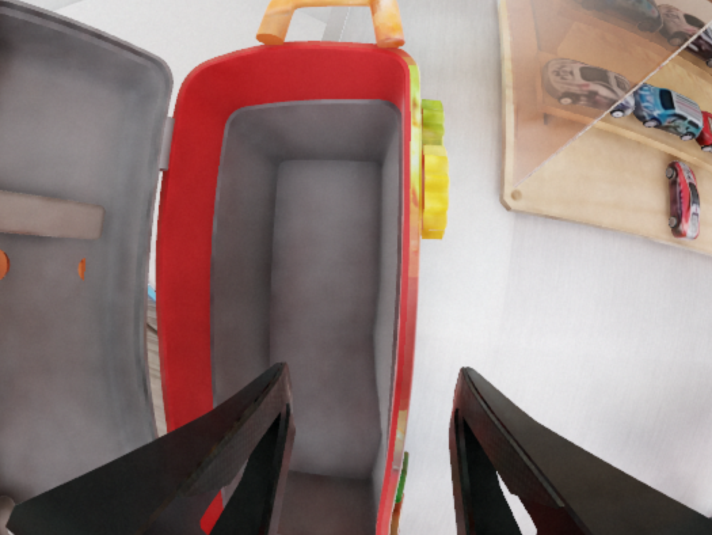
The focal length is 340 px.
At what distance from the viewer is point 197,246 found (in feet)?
0.511

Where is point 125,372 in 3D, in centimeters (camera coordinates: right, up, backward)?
(-10.8, -4.9, -12.8)

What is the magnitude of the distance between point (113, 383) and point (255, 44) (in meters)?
0.551

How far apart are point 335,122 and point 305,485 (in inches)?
9.57

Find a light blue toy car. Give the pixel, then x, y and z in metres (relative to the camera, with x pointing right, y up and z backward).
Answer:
(647, 103), at (0.186, 0.106, -0.142)

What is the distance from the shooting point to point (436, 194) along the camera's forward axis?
117mm

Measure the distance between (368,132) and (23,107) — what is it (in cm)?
18.2

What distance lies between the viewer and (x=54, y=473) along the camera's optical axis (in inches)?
3.63

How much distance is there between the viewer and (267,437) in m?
0.083

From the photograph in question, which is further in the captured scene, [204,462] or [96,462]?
[96,462]

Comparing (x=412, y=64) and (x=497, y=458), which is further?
(x=412, y=64)

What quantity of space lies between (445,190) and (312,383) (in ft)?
0.538

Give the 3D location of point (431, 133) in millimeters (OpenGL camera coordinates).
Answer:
(30, 53, -126)

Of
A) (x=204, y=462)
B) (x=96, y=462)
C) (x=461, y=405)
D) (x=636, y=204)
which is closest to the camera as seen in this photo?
(x=204, y=462)

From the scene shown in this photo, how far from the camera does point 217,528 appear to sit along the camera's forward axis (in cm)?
6.3

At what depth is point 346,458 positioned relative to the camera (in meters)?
0.219

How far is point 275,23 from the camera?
0.367 feet

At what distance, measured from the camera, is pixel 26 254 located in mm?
93
